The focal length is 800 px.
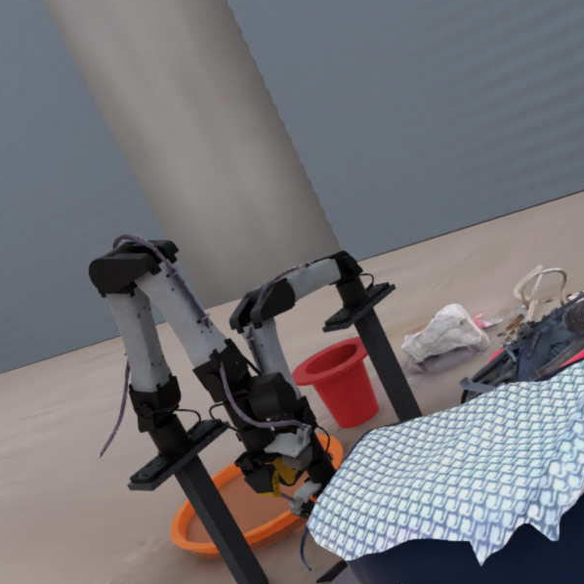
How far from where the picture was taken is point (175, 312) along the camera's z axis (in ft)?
4.423

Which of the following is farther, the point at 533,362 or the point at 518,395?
the point at 533,362

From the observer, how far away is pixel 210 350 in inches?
52.97

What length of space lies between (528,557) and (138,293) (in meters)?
0.852

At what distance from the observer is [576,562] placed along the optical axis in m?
0.709

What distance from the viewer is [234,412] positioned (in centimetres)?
137.8

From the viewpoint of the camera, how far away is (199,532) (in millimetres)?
1896

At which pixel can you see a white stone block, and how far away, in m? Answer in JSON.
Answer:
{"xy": [457, 343], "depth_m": 2.231}

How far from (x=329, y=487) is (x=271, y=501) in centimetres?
79.7

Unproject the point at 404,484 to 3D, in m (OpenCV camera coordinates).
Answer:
(0.139, 0.238, 0.964)

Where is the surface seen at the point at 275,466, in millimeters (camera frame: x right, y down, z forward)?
(-30, 322, 1459)

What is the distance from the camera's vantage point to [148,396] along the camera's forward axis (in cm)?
144.3

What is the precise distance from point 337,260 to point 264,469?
2.041 ft

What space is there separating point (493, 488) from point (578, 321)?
0.668 metres

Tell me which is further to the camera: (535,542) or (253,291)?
(253,291)

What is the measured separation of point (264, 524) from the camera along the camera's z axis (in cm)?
171.7

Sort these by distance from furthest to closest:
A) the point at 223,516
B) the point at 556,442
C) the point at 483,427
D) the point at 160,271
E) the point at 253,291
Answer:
the point at 253,291 → the point at 223,516 → the point at 160,271 → the point at 483,427 → the point at 556,442

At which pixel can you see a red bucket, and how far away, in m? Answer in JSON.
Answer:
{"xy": [334, 386], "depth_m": 2.096}

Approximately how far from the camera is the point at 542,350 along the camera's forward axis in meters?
1.446
